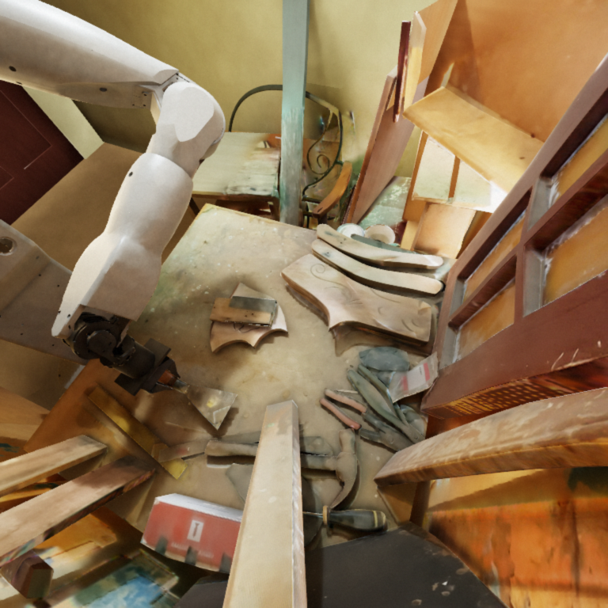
[INFO] more distant of the leaning wooden slat at (x=82, y=446) / point (x=199, y=531): The leaning wooden slat at (x=82, y=446)
[INFO] more distant of point (x=589, y=88) / the worn wooden board at (x=498, y=444): Point (x=589, y=88)
[INFO] more distant of the orange handled scraper at (x=222, y=401) / the long wooden slat at (x=275, y=532): The orange handled scraper
[INFO] more distant of point (x=537, y=255) / point (x=113, y=216): Point (x=113, y=216)
[INFO] more distant of point (x=52, y=514) / point (x=531, y=305): Point (x=52, y=514)
